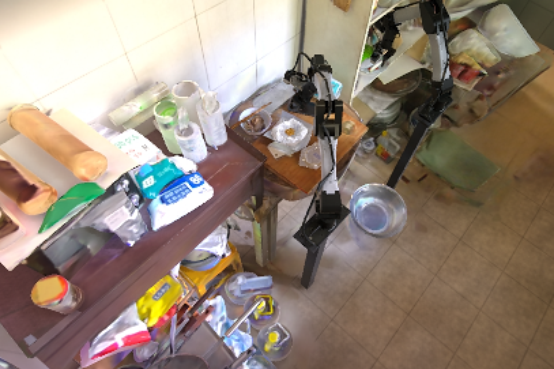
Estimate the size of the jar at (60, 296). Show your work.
Real size ≈ 11.9 cm
Opposite edges: (35, 284), (80, 306)
Size in the image = √((80 − 35)² + (306 − 284)²) = 50 px
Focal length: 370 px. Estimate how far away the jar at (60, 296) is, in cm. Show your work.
Depth = focal length × real size ÷ size in the image = 370 × 11.9 ÷ 50 = 88.1 cm
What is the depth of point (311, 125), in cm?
154.9
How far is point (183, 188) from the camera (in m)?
1.08
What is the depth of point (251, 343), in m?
1.59
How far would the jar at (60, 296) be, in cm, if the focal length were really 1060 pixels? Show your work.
Depth = focal length × real size ÷ size in the image = 1060 × 11.9 ÷ 50 = 252.3 cm
